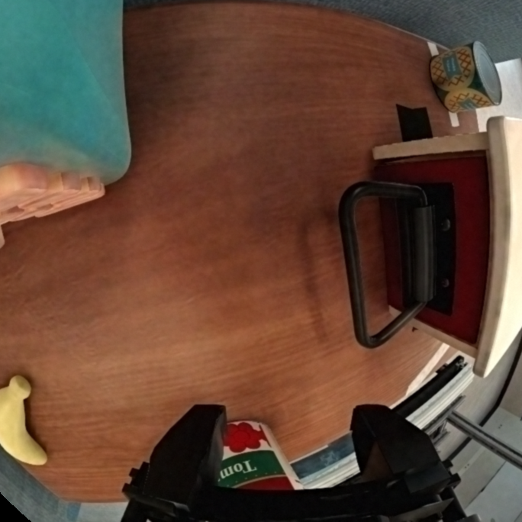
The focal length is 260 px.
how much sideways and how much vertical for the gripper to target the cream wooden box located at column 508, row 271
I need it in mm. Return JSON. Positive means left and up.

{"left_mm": -106, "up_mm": 52}

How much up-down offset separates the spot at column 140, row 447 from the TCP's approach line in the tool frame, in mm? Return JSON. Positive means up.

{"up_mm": -101}

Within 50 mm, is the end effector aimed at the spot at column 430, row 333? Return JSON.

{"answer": false}

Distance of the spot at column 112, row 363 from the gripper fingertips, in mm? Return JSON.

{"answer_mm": 112}

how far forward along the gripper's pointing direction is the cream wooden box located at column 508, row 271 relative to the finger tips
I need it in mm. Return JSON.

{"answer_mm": 12}

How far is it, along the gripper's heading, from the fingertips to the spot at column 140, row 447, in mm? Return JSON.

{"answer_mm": 32}

